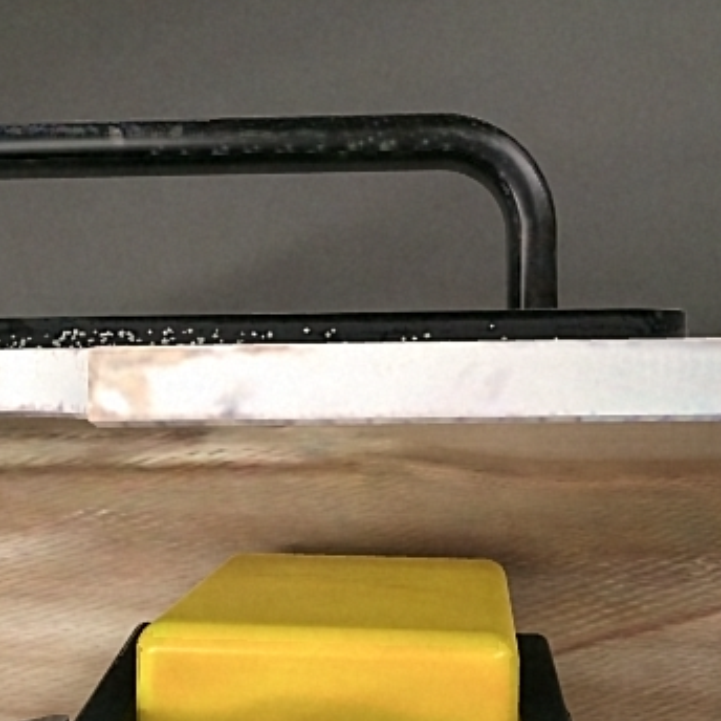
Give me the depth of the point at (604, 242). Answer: 297 mm
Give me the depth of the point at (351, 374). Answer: 110 mm
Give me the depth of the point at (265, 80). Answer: 306 mm
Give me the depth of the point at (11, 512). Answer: 185 mm
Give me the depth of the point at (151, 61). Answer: 309 mm
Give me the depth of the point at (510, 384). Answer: 109 mm
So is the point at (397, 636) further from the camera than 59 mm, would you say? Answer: yes
